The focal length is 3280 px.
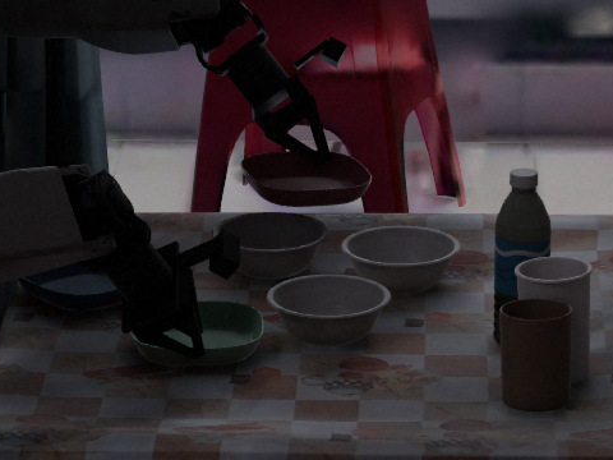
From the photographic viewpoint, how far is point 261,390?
3.445 metres

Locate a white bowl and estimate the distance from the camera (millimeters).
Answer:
[410, 257], 3787 millimeters

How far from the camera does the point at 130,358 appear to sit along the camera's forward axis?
139.22 inches

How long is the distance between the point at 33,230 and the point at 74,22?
2.304 ft

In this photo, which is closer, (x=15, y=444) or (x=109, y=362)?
(x=15, y=444)

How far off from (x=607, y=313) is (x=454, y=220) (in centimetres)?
33.6

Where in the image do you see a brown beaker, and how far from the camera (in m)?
(540, 385), 3.362 m

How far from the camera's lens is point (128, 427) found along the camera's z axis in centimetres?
332.8

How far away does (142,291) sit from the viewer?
3.376 m

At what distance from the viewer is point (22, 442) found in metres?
3.285

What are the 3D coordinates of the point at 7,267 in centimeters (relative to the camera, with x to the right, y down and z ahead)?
(-29.6, 3.7, 324.0)

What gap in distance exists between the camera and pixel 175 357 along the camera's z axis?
348.7 cm

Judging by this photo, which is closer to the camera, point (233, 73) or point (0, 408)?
point (0, 408)

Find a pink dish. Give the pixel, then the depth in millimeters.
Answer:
(261, 170), 3871 millimeters

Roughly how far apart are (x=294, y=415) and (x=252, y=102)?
61.5 centimetres

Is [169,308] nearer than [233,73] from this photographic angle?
Yes

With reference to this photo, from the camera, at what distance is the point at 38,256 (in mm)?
3236

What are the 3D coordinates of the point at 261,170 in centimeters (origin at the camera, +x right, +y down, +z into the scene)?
(-5.3, -7.0, 387.1)

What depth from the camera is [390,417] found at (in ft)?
11.065

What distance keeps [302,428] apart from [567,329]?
29.2 cm
